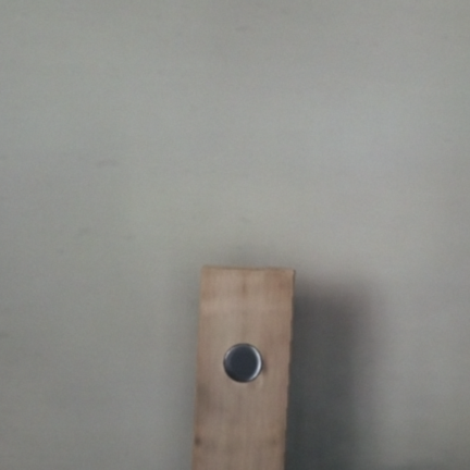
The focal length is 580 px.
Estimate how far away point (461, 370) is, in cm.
13.8
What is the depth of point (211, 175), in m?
0.136
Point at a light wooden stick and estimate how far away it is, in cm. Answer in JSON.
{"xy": [246, 347], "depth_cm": 10.6}
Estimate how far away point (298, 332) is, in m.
0.137
